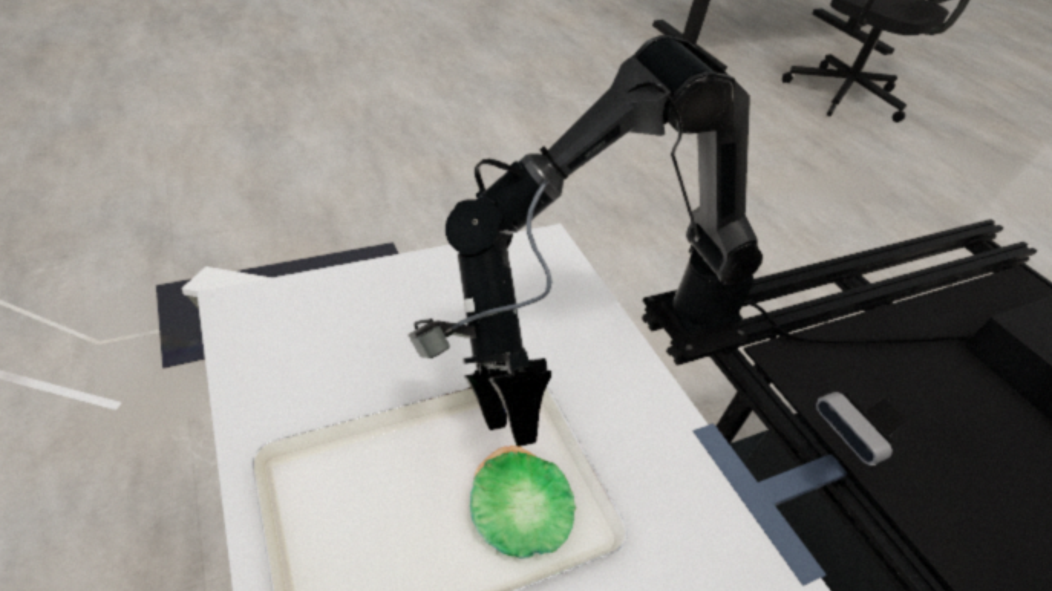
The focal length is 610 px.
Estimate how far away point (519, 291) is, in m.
0.946
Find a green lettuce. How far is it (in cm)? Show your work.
Position in the image: (506, 504)
Edges: (470, 495), (573, 516)
Size in the image = sqrt((573 - 470)^2 + (516 - 495)^2) = 105 px
Actual size: about 11.6 cm
Distance from the camera = focal length * actual size / size in the image = 610 * 11.6 / 105 = 67.4 cm
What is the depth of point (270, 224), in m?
2.151
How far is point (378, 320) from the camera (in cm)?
87.7
